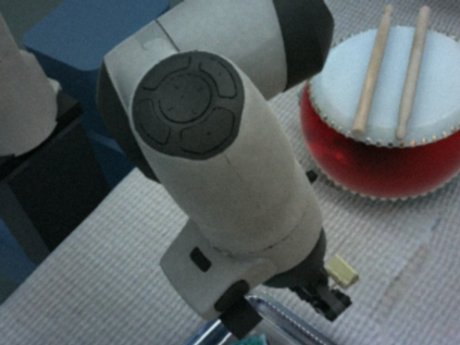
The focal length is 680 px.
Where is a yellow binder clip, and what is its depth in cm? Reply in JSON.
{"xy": [336, 267], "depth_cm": 69.2}
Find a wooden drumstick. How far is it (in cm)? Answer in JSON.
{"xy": [380, 44], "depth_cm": 84.7}
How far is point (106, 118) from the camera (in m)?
0.47
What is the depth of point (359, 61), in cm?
85.7
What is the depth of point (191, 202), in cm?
42.1
